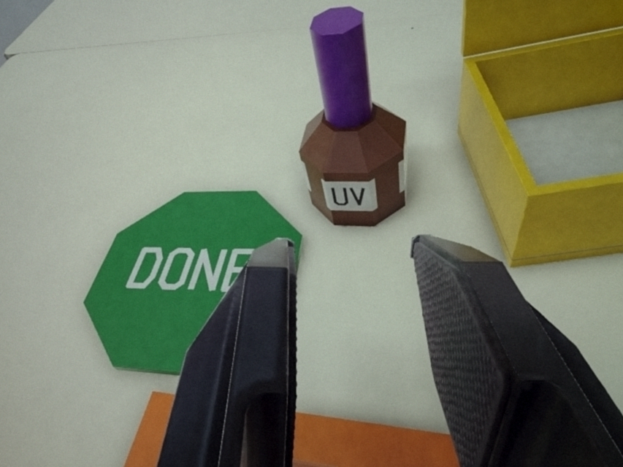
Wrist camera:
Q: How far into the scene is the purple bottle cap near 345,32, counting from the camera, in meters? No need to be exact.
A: Looks like 0.16 meters.
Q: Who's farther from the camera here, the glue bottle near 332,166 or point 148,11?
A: It's point 148,11.
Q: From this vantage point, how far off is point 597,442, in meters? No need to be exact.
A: The camera is 0.05 meters from point 597,442.
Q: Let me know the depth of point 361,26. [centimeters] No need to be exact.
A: Roughly 16 centimeters from the viewpoint.
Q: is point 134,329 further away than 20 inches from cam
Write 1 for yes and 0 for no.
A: 0
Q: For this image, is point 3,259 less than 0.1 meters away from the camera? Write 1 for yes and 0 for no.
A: 0
